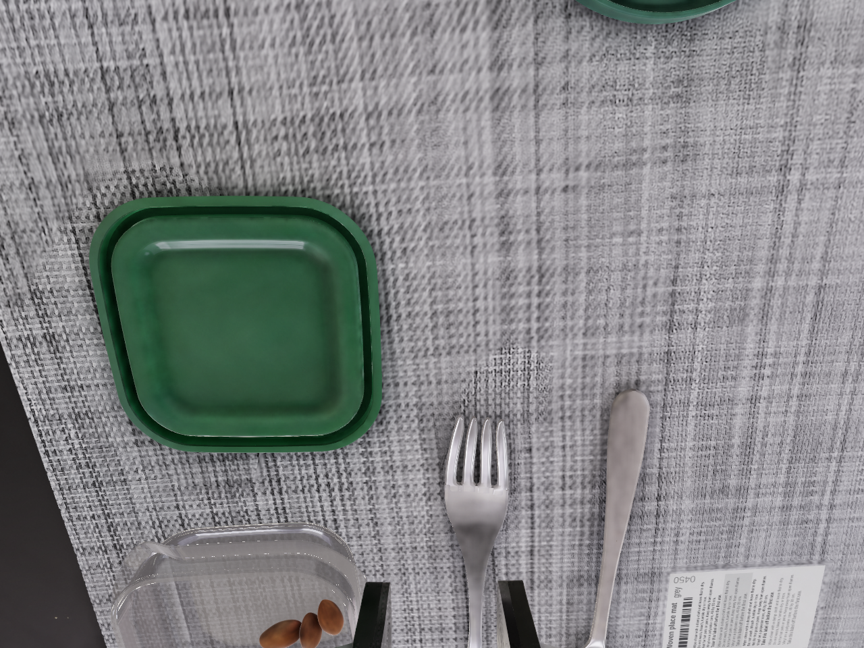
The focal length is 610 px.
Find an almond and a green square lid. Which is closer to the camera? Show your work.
Almond: pixel (330, 614), depth ≈ 24.0 cm
Green square lid: pixel (265, 320), depth ≈ 20.0 cm
Compare the depths: 20.0 < 24.0
Closer: green square lid
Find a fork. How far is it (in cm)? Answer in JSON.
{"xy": [476, 509], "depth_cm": 22.8}
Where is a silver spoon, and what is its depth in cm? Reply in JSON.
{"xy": [631, 445], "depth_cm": 21.7}
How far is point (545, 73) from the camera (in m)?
0.176
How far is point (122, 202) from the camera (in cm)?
19.0
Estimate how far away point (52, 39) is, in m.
0.172
